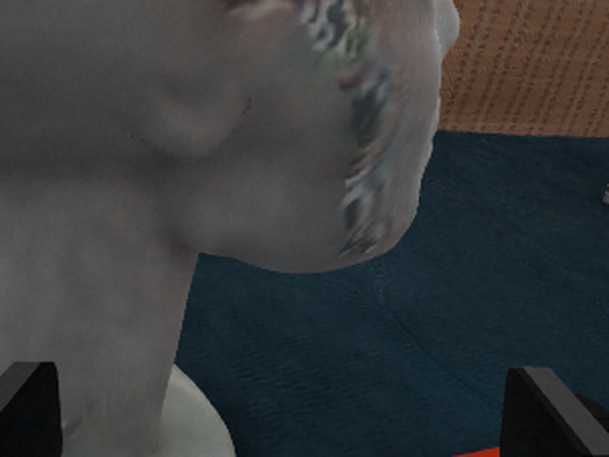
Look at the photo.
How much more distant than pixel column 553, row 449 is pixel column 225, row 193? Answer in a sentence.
The front-to-back separation from pixel column 553, row 449 back to pixel column 225, row 193 is 69 mm.
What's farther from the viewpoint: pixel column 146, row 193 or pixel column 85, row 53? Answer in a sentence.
Of pixel column 146, row 193 and pixel column 85, row 53, the more distant from the viewpoint is pixel column 146, row 193.
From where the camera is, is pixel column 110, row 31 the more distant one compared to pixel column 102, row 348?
no
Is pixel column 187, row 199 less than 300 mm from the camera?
yes
